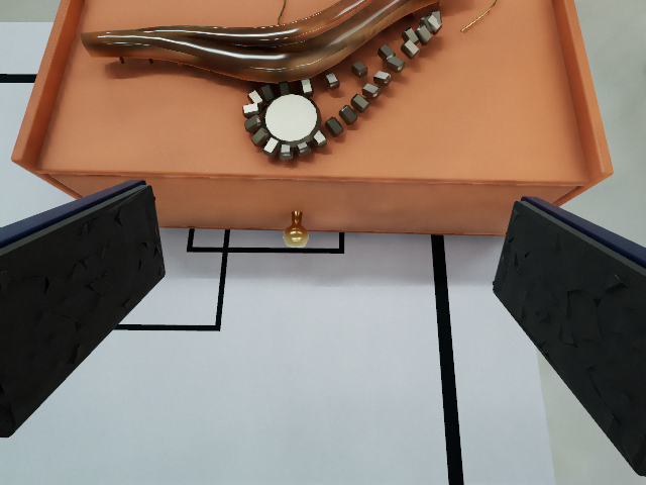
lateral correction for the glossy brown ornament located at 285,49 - left
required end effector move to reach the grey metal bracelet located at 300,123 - left by 1 cm; up by 2 cm; forward by 7 cm
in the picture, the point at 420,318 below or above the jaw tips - below
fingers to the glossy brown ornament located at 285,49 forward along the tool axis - 9 cm
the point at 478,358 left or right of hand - right
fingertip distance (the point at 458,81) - 12 cm
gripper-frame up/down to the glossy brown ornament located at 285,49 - up by 5 cm
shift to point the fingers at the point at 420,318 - right by 5 cm; down by 9 cm
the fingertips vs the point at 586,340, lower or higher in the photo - higher
